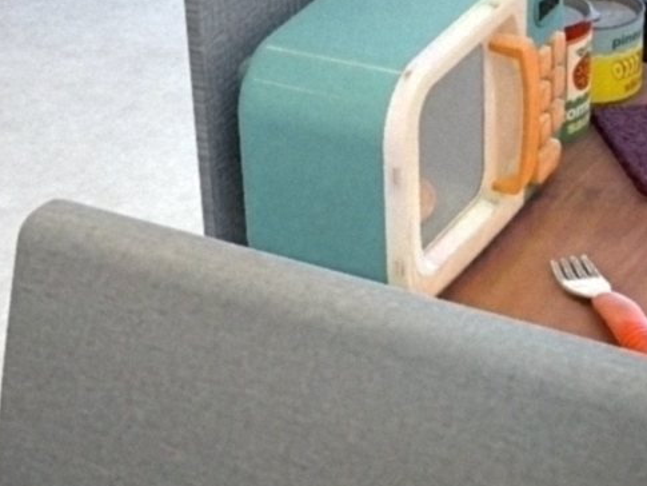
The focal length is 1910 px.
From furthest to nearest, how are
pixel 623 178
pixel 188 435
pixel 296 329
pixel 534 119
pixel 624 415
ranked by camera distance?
pixel 623 178, pixel 534 119, pixel 188 435, pixel 296 329, pixel 624 415

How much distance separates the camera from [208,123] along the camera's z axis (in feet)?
3.50

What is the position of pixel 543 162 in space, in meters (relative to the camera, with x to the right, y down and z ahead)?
(0.135, -0.049, 1.175)

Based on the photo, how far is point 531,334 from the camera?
0.85m

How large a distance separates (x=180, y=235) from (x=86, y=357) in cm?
8.9

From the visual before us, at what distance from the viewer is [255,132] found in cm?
104.3

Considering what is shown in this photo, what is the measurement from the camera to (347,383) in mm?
893

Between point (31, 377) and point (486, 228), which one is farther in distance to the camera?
point (486, 228)

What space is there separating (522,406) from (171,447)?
0.703 feet

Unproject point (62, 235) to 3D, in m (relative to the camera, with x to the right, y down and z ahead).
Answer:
(-0.131, -0.004, 0.957)

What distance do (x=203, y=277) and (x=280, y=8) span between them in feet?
0.81

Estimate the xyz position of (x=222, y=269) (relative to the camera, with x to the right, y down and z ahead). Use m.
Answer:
(-0.049, 0.012, 0.915)

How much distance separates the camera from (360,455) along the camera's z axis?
90.8cm

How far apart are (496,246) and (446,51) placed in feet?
0.53

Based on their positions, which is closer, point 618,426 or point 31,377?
point 618,426

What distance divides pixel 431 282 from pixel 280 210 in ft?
0.31

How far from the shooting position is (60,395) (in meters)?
1.00

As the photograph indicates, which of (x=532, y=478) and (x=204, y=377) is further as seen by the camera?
(x=204, y=377)

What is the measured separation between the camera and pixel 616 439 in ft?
2.70

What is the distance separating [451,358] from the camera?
2.803 feet

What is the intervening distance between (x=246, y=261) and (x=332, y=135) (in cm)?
12.7

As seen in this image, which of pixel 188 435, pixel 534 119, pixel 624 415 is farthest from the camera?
pixel 534 119

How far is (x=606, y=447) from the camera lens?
829 millimetres
